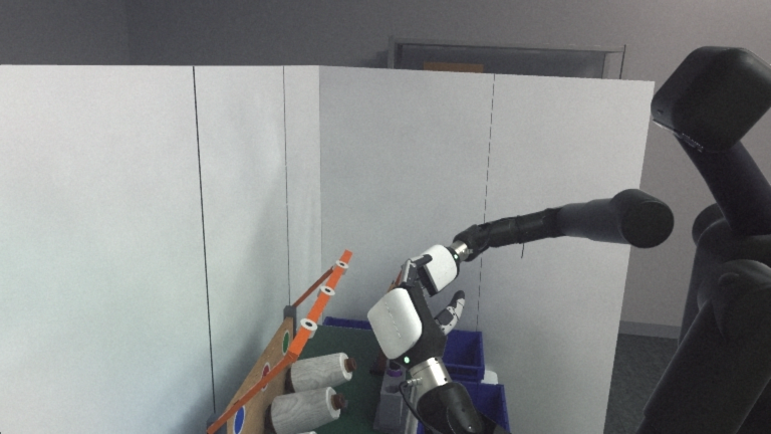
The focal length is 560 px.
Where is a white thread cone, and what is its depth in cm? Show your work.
Location: (282, 409)
Opposite edges: (269, 417), (345, 404)
Span in the image = √((345 − 269)² + (417 − 404)²) = 77 px
True span ≈ 13.3 cm
Depth = focal length × true span / span in the image = 560 × 13.3 / 77 = 96.7 cm
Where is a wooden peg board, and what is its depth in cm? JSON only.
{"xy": [274, 384], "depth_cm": 104.0}
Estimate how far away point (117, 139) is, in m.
0.732
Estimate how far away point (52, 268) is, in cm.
64.7
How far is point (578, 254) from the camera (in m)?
1.575
